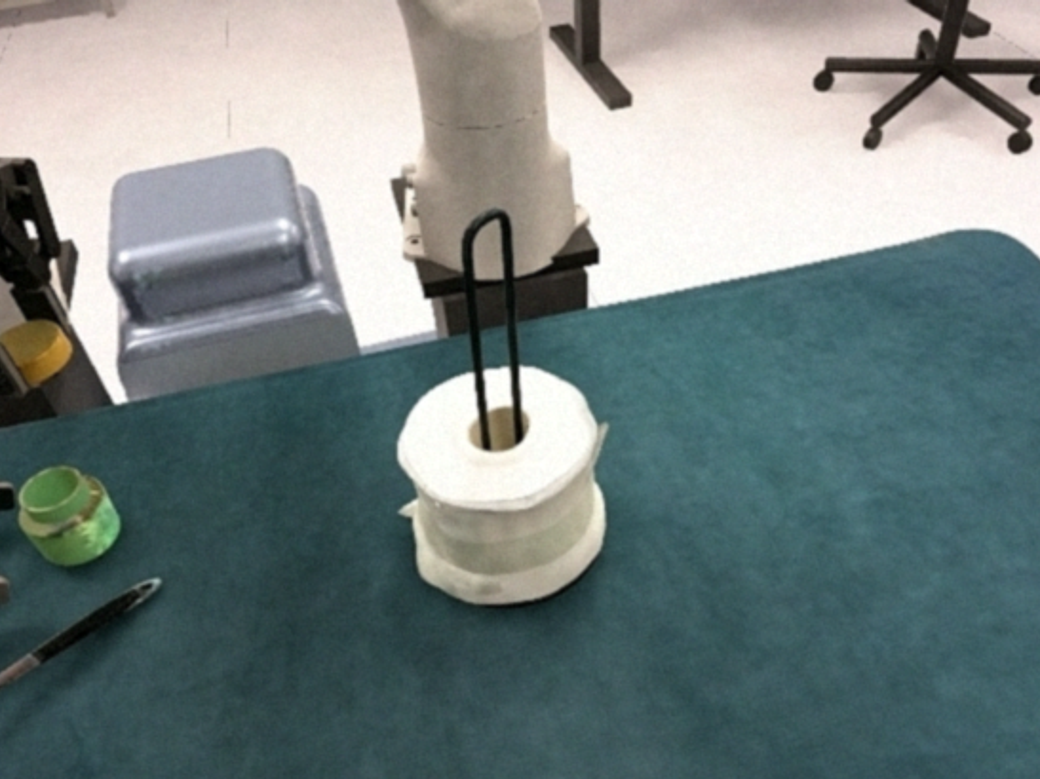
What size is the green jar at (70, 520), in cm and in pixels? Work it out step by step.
Physical size ~ 7.0 cm
Endpoints: (39, 473), (94, 556)
Size in the image = sqrt((94 - 39)**2 + (556 - 473)**2) = 100 px
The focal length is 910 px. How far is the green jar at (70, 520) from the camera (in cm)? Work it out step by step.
Distance from the camera = focal length * physical size / size in the image = 910 * 7.0 / 100 = 63.7 cm
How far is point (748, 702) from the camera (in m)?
0.545
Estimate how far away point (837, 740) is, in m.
0.525
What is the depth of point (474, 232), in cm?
45.0
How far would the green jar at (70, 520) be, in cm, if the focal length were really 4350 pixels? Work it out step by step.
Distance from the camera = focal length * physical size / size in the image = 4350 * 7.0 / 100 = 304.5 cm
